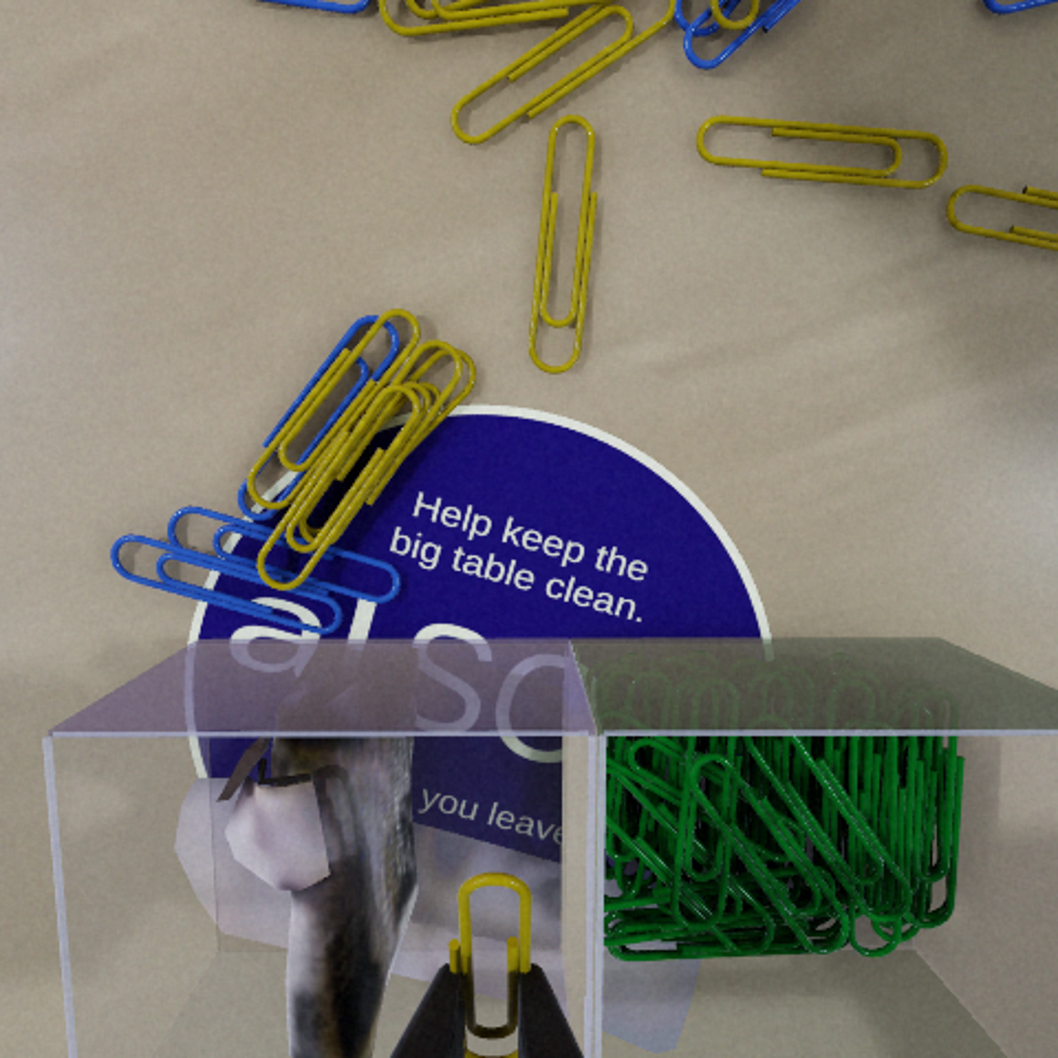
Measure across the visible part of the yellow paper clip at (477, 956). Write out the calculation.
True span ≈ 1.1 cm
Opposite edges: (449, 956), (531, 956)
Apparent span = 531 − 449 = 82 px
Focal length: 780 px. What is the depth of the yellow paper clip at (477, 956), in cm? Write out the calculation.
Distance from the camera = focal length × true span ÷ apparent span = 780 × 1.1 ÷ 82 = 10.5 cm
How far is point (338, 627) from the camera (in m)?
0.167
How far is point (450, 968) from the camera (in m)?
0.106
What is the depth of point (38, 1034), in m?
0.181
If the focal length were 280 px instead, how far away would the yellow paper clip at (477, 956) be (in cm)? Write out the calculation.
Distance from the camera = focal length × true span ÷ apparent span = 280 × 1.1 ÷ 82 = 3.8 cm
